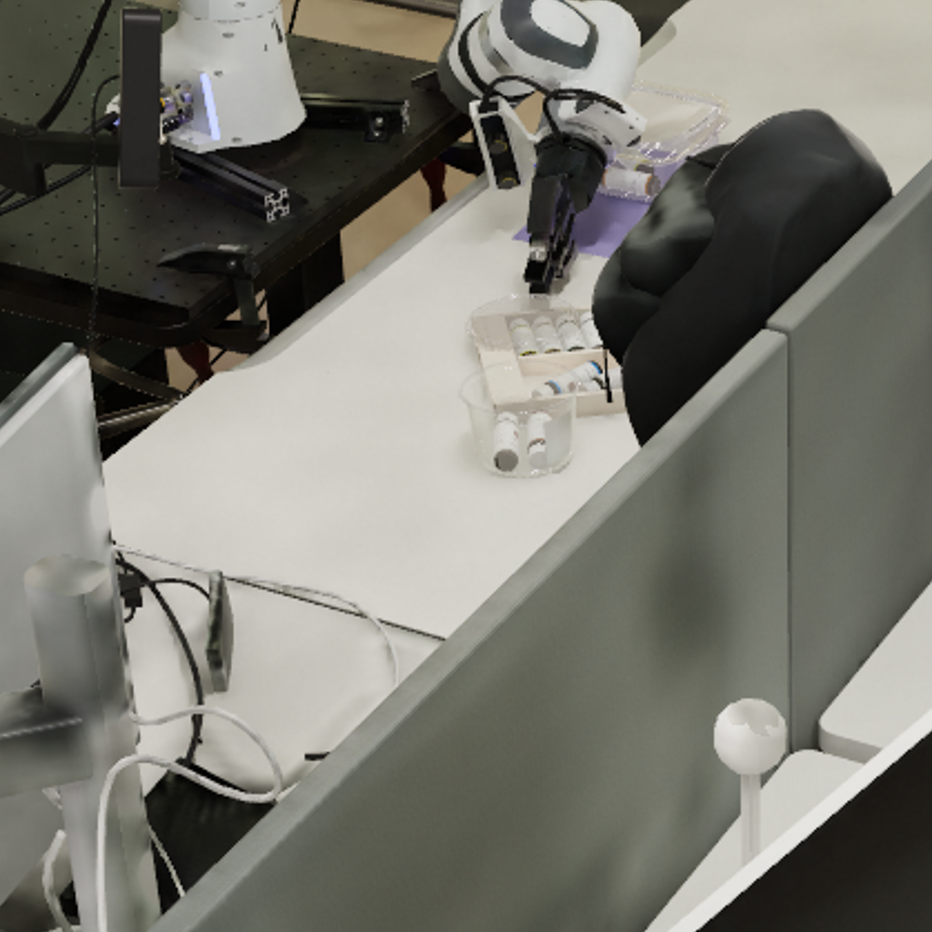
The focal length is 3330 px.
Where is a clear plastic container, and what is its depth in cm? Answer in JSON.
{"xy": [534, 425], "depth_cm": 315.6}
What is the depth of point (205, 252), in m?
3.45
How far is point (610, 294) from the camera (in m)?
2.75
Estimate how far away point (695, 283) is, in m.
2.70
